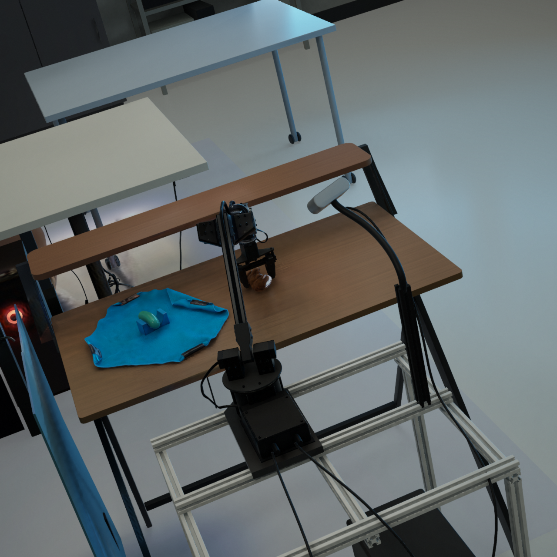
Question: Checking: how far is the blue block at [161, 313] from my camera right now? Measure in m.
Answer: 1.99 m or so.

Question: Checking: how far is the blue cloth at [186, 321] from my camera right now? Measure in m.
Answer: 1.99 m or so.

Question: Checking: how far is point [425, 553] from my camera right now? Measure in m.
Answer: 1.63 m or so.

